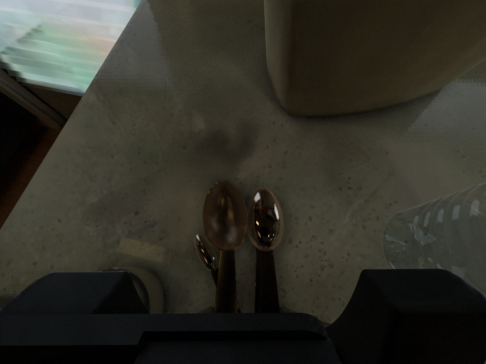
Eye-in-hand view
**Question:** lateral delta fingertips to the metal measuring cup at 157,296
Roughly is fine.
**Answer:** left: 6 cm

